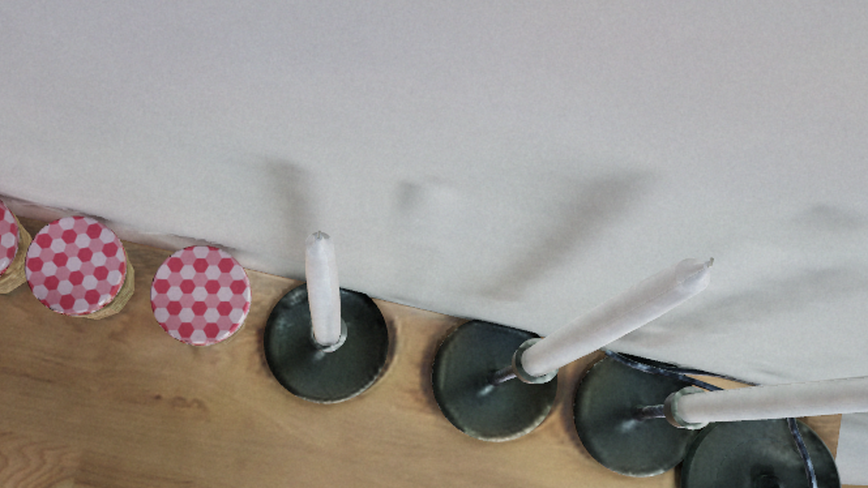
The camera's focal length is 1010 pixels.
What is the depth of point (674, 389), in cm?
94.5
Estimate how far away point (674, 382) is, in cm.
94.7
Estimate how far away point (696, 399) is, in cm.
76.9
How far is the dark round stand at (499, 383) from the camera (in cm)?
94.5
